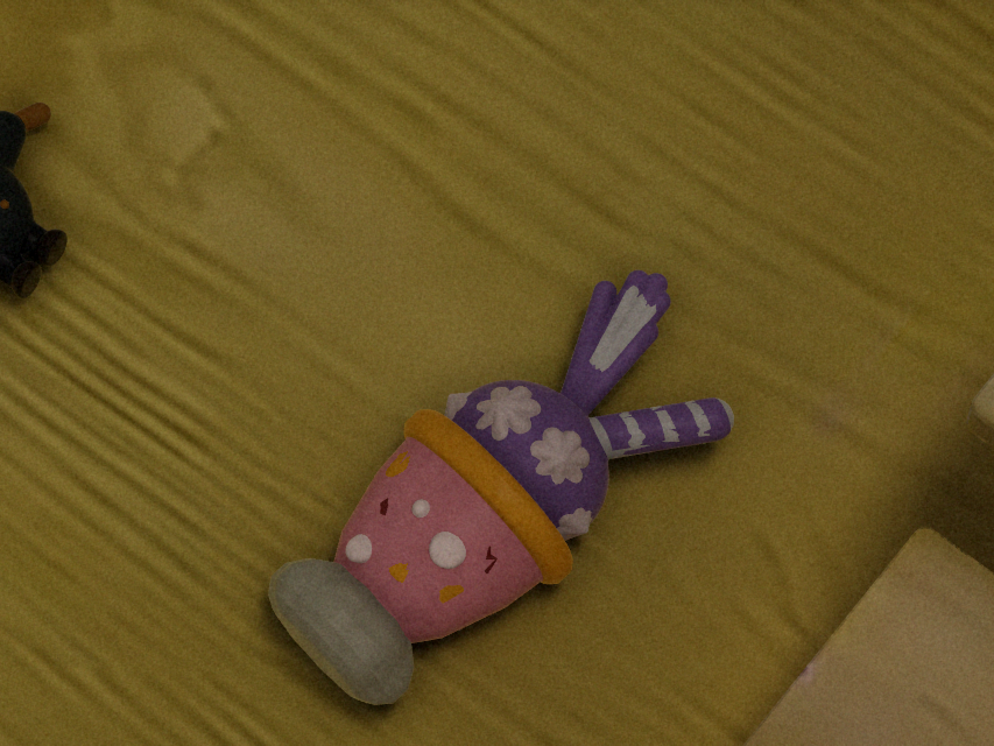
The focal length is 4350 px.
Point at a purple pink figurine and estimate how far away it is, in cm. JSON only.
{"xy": [499, 456], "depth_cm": 89.8}
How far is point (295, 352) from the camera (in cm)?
94.3
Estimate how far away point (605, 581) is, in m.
0.923
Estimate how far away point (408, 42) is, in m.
0.971
